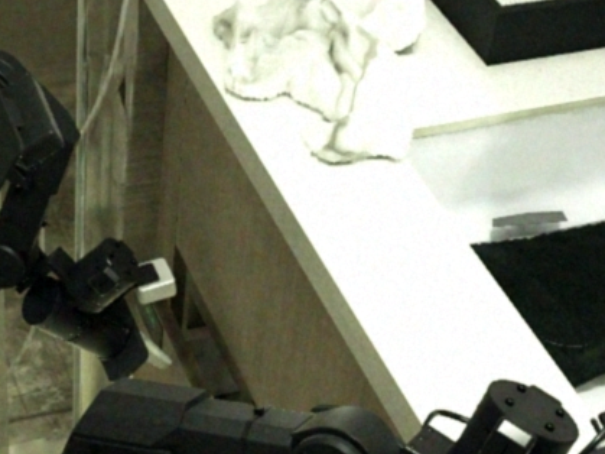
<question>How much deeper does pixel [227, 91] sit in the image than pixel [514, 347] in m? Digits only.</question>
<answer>0.22</answer>
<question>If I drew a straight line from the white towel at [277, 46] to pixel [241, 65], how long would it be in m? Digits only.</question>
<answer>0.04</answer>
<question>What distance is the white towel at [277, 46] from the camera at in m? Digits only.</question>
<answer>1.38</answer>
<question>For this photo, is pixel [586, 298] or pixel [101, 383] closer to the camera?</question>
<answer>pixel [586, 298]</answer>
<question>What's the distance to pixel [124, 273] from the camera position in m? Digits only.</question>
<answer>1.47</answer>
